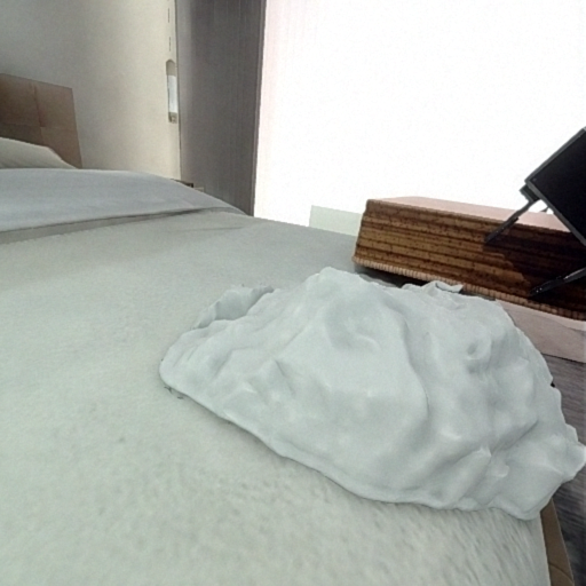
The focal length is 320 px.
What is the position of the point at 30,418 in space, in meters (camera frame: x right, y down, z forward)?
(-0.209, 0.100, 0.254)

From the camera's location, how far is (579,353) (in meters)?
1.448

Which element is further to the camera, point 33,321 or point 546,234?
point 546,234

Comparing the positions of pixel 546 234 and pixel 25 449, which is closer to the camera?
pixel 25 449

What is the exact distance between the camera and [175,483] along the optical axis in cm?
22.1

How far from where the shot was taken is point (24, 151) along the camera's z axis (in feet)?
4.427

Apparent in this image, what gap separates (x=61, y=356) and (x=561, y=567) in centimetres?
65.8

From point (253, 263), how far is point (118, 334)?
0.322 metres

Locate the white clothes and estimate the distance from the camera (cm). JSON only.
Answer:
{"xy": [419, 393], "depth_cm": 20.5}

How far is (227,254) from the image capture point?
686mm

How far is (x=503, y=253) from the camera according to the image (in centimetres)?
48.9

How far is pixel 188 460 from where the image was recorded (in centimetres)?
23.7

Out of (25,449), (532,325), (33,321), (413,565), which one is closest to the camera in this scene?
(413,565)

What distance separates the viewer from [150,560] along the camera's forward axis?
18.0 cm

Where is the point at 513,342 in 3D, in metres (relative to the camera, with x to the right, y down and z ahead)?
(0.193, 0.044, 0.279)

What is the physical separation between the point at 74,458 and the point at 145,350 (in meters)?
0.133

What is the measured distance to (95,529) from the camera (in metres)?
0.190

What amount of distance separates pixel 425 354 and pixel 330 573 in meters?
0.152
